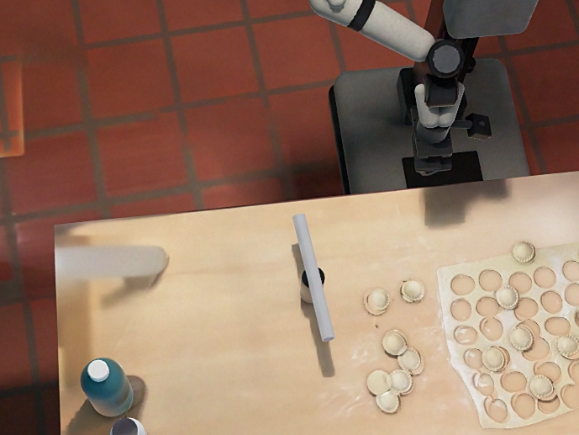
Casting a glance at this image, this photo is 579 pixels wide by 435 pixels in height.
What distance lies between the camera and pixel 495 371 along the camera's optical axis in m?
1.941

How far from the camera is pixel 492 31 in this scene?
2.130m

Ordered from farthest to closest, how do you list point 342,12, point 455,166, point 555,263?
point 455,166, point 555,263, point 342,12

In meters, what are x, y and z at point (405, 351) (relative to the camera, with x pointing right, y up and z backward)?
(0.218, -0.252, -1.950)

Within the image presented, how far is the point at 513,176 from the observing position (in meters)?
2.679

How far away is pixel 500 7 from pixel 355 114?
29.12 inches

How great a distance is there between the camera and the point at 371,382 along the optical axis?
1919 mm

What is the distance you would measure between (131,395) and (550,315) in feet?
2.647

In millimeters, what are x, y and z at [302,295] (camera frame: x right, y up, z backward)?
(24, -148, -1975)

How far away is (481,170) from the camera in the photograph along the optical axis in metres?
2.677

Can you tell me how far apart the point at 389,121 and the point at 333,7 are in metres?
1.029

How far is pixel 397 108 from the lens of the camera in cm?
274.6

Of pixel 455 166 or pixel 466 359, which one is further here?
pixel 455 166

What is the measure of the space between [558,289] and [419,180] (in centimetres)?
71.4

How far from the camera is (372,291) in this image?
6.544ft

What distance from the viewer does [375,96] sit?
108.59 inches

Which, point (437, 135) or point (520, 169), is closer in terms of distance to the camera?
point (437, 135)

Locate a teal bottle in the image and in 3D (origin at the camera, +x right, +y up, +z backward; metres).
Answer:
(114,391), at (-0.295, -0.294, -1.760)
